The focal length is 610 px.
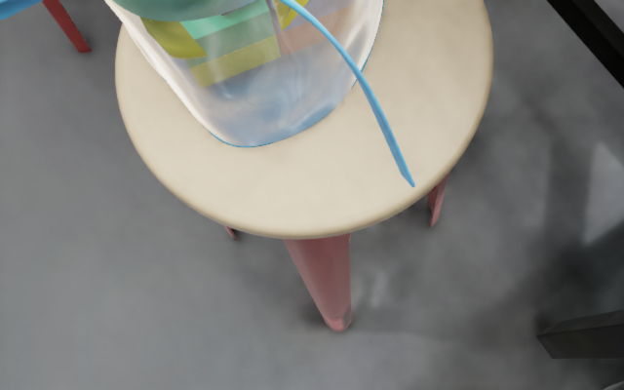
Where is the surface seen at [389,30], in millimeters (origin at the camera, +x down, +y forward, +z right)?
(-145, 535, 68)

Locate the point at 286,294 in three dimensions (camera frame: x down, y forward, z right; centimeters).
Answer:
(19.2, 116.4, -5.0)

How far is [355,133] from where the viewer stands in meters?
0.512

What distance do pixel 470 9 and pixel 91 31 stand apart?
1.050m

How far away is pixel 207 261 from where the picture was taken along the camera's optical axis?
3.910 feet

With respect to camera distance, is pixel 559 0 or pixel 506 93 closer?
pixel 559 0

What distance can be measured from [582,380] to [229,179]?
0.870m

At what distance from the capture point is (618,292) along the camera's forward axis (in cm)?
112.1

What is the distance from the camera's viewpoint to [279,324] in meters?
1.150

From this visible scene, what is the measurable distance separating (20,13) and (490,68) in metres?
1.219

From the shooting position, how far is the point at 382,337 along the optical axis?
113.0 centimetres

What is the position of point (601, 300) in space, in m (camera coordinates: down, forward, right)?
(0.195, 1.120, 0.533)

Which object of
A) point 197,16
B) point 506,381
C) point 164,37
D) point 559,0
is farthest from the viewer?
point 506,381

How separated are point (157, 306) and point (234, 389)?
0.716 feet

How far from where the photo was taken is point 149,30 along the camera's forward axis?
0.336 metres

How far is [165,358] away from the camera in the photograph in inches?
45.18

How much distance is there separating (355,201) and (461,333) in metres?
0.716

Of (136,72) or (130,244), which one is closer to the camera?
(136,72)

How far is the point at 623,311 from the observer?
2.704 ft

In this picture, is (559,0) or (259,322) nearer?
(559,0)

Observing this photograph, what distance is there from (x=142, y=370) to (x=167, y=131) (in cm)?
75.6

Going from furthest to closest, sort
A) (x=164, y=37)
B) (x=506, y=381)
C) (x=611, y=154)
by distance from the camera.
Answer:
(x=611, y=154), (x=506, y=381), (x=164, y=37)

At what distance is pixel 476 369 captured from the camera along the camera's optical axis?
3.619ft
